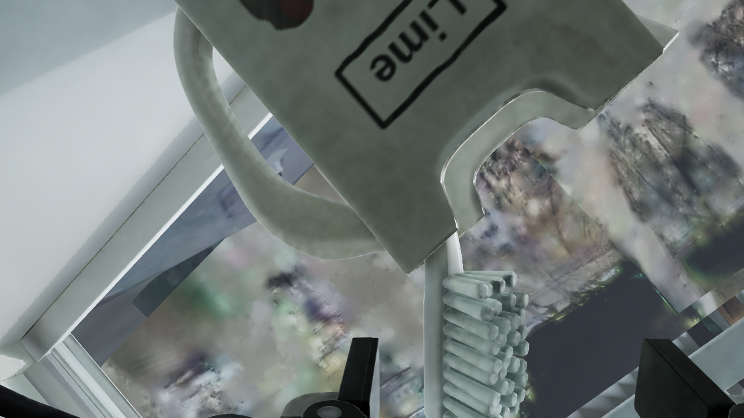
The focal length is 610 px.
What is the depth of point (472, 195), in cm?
29.4
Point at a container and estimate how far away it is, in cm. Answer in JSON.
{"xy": [490, 54], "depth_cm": 20.0}
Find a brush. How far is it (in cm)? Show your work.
Pixel: (460, 328)
Edges: (423, 339), (525, 337)
Span in the image = sqrt((525 - 423)^2 + (339 - 337)^2) = 102 px
True span ≈ 4.0 cm
Distance = focal length * true span / span in the image = 610 * 4.0 / 102 = 23.9 cm
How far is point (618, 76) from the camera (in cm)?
19.2
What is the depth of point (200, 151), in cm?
43.2
